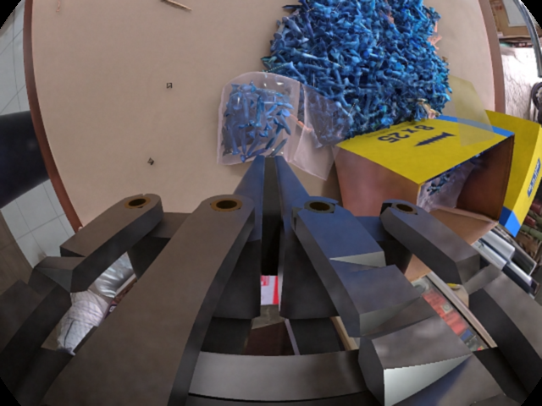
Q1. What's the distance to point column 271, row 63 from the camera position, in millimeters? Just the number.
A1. 148

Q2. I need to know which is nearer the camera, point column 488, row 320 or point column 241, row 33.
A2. point column 488, row 320

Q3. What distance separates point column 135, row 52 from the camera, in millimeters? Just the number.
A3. 130

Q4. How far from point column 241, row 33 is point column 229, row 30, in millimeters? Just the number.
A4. 10

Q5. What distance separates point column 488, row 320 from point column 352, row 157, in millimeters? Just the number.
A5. 153

